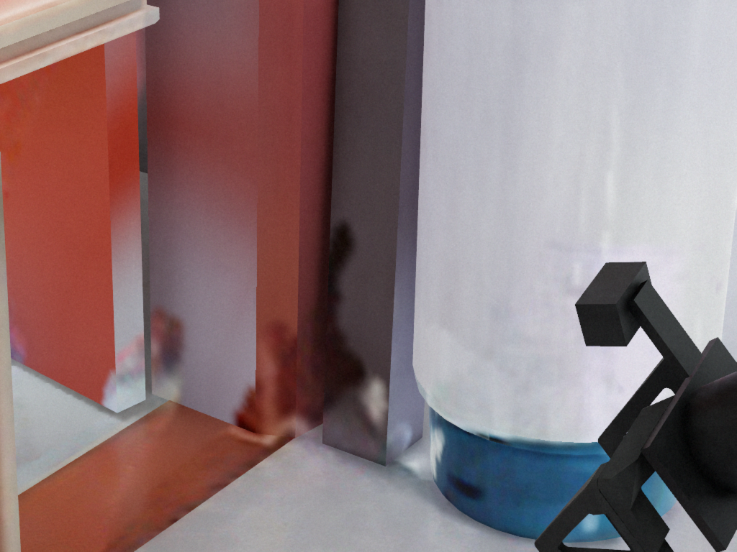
Input: For the log: distance between point (664,546) and point (113,185)? (Unit: meters)
Output: 1.00 metres
Input: What's the camera's distance to point (113,185)? (Unit: meters)
Output: 1.87 metres
Input: How far is point (694,430) from where the picture was taken? (Unit: meters)
Output: 0.97 metres
